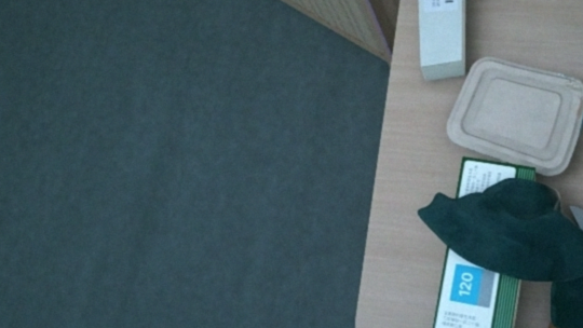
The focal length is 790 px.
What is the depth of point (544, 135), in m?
1.025
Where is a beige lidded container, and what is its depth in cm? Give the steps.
Location: (517, 121)
Endpoints: (459, 91), (578, 133)
Apparent size = sqrt((578 - 459)^2 + (133 - 91)^2) = 126 px
Physical size ≈ 16.5 cm
Distance = focal length * physical size / apparent size = 790 * 16.5 / 126 = 103.5 cm
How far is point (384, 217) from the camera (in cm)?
107.5
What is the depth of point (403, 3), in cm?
117.9
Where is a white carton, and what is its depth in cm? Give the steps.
Location: (445, 19)
Endpoints: (419, 30), (465, 28)
Apparent size = sqrt((465 - 419)^2 + (30 - 28)^2) = 46 px
Physical size ≈ 6.3 cm
Distance = focal length * physical size / apparent size = 790 * 6.3 / 46 = 108.2 cm
